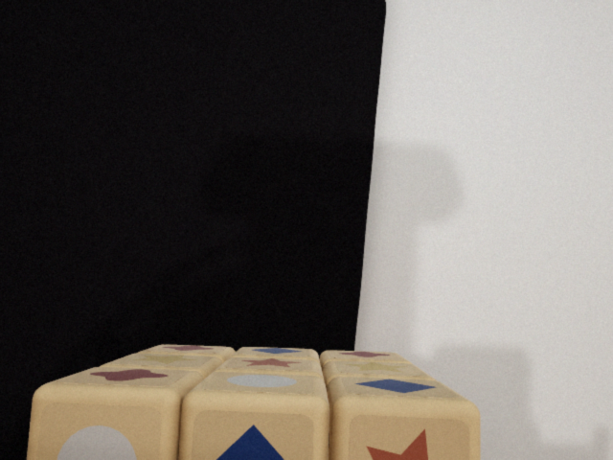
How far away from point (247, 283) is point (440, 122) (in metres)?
0.09

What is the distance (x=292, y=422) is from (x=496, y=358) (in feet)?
0.41

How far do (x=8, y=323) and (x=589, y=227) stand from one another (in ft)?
0.63

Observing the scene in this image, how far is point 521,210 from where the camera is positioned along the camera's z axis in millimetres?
175

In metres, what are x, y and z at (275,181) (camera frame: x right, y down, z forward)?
(-0.010, -0.016, 0.171)

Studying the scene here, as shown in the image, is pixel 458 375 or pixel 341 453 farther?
pixel 458 375

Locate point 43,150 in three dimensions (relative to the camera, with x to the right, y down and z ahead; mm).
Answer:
(-86, -26, 171)

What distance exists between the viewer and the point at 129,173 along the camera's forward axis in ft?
0.56

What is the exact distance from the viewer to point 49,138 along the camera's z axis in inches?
6.76

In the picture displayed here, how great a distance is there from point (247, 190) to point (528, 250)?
0.312 ft

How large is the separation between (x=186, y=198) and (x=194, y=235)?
0.040 feet

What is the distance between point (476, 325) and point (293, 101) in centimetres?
9.5

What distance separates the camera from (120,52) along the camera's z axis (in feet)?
0.57

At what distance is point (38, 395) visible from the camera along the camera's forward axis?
65 millimetres

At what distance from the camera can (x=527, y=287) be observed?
0.566 ft

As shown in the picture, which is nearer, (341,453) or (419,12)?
(341,453)

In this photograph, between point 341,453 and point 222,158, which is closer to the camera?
point 341,453

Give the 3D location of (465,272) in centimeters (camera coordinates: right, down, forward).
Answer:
(5.2, 1.4, 17.3)

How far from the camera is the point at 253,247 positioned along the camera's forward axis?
168 millimetres

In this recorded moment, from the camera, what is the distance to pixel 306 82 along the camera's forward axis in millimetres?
174

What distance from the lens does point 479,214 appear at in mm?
175
